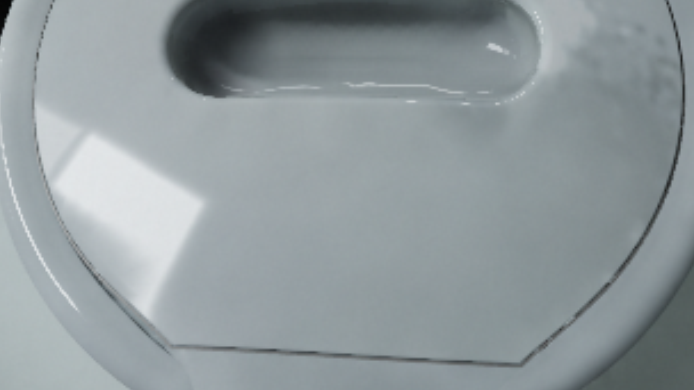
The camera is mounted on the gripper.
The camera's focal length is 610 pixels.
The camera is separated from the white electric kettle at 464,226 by 0.088 m.
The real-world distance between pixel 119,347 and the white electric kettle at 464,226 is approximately 0.053 m.
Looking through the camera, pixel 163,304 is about 0.088 m away.
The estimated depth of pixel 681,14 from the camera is 0.100 m.
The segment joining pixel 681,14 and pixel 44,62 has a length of 0.104 m.
